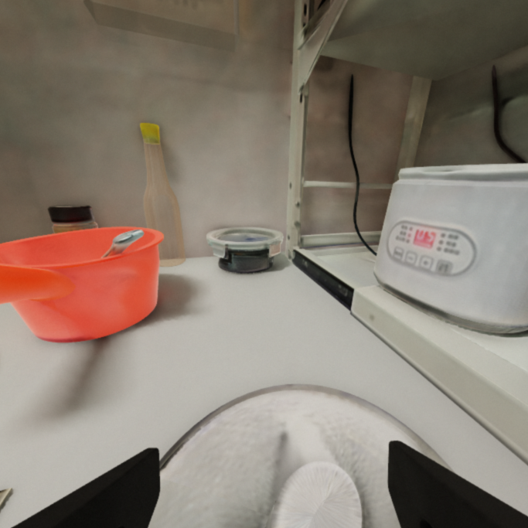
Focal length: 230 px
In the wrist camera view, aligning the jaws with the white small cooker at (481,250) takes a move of 17.5 cm to the right and 6.4 cm up.
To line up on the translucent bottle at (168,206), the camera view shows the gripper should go up.
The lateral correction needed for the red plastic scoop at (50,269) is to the left.
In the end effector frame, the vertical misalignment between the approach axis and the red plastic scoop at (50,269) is 4.7 cm up.
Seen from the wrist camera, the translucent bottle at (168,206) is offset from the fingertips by 20.3 cm to the left.
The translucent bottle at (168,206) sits 42.4 cm from the camera.
